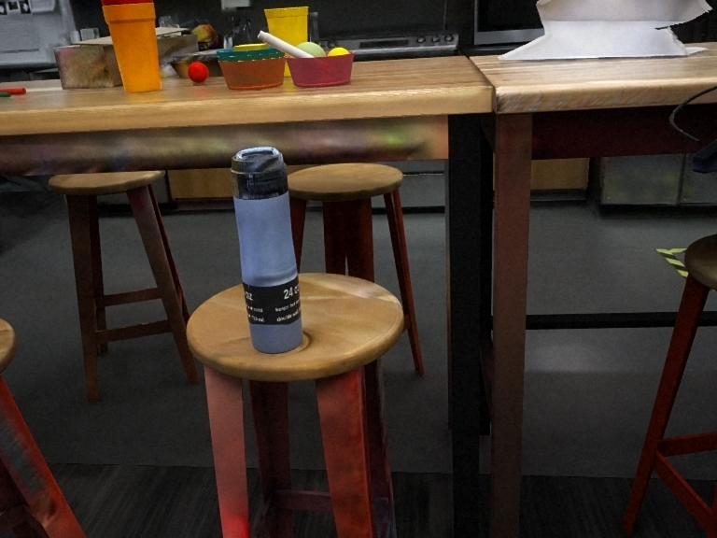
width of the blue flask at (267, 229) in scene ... 7.3 cm.
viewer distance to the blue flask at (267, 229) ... 82.2 cm.
